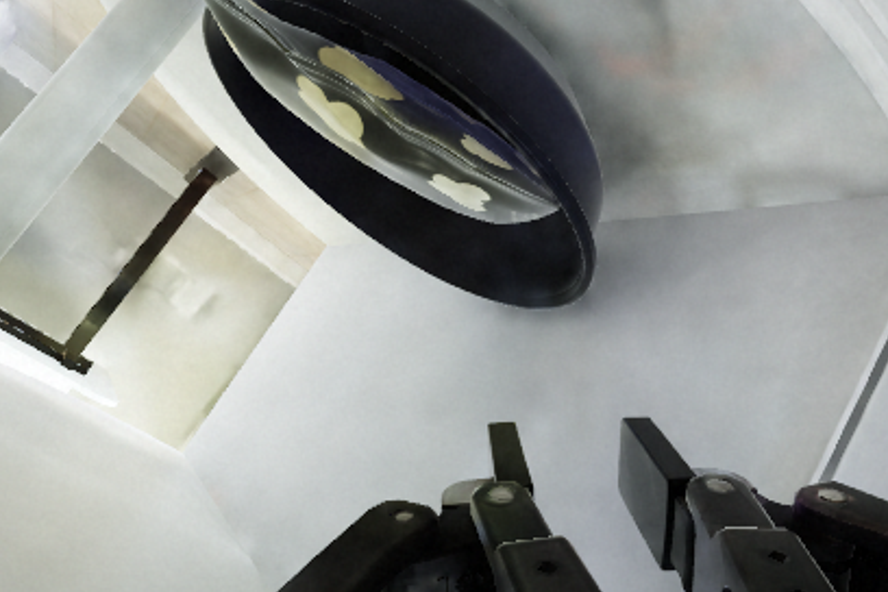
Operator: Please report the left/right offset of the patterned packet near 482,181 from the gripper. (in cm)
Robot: 2.2 centimeters left
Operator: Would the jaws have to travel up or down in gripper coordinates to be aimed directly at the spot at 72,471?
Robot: down
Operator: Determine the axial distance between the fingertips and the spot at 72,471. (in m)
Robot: 0.162 meters
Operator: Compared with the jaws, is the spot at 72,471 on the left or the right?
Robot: left
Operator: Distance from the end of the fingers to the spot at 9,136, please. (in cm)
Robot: 29.0 centimeters
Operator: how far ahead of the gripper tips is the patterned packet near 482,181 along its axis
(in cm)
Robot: 1.7 centimeters
